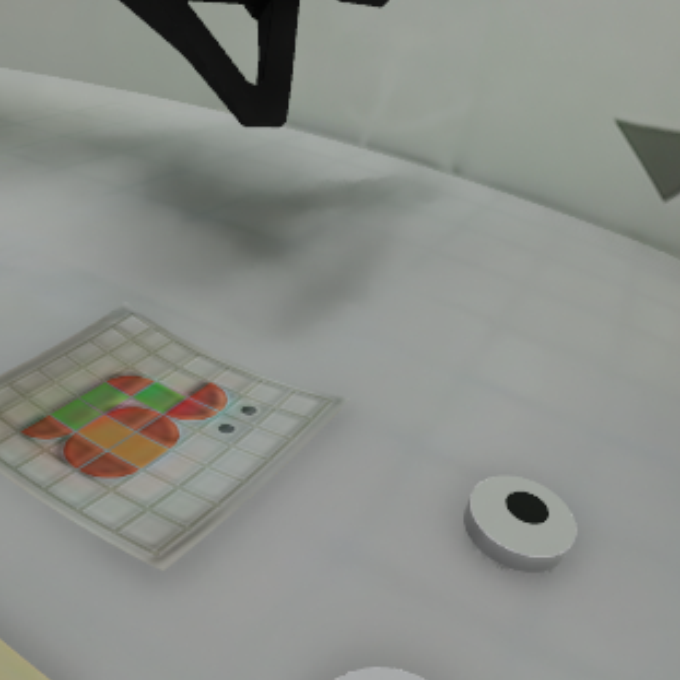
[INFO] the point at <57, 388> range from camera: 15.3 centimetres
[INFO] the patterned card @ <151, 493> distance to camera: 13.2 centimetres
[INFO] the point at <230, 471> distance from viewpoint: 14.3 centimetres
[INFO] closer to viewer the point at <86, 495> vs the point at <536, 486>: the point at <86, 495>
